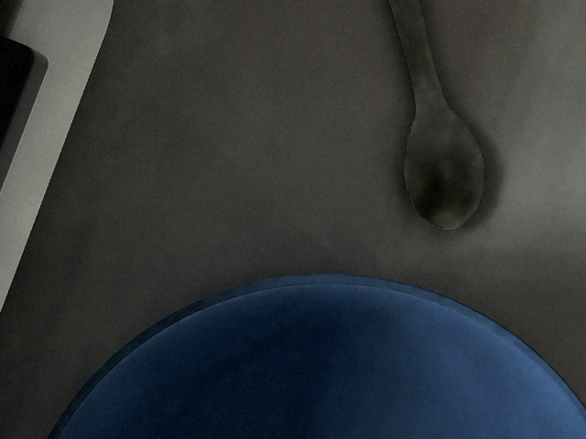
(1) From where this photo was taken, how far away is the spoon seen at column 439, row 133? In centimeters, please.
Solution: 26.3 cm
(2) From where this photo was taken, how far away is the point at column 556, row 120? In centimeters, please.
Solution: 26.6 cm
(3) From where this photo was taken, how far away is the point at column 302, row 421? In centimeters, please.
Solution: 26.1 cm
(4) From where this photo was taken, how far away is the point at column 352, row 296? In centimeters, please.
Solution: 23.4 cm
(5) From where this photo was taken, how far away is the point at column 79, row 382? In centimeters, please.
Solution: 27.4 cm
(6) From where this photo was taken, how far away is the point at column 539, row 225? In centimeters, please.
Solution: 26.8 cm
